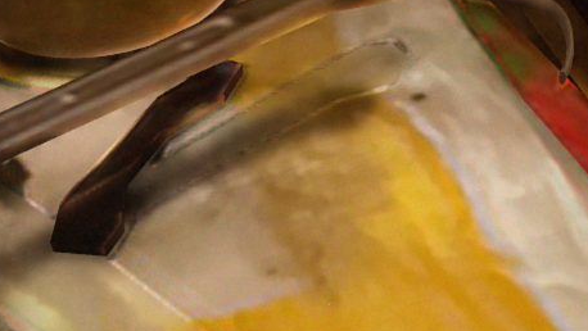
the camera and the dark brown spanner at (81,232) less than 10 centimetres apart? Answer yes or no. No.
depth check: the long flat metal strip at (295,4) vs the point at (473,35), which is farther The point at (473,35).
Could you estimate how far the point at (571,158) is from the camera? 22.6 centimetres.
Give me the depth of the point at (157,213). 23.2 centimetres.
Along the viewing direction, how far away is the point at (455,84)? 25.4 centimetres.
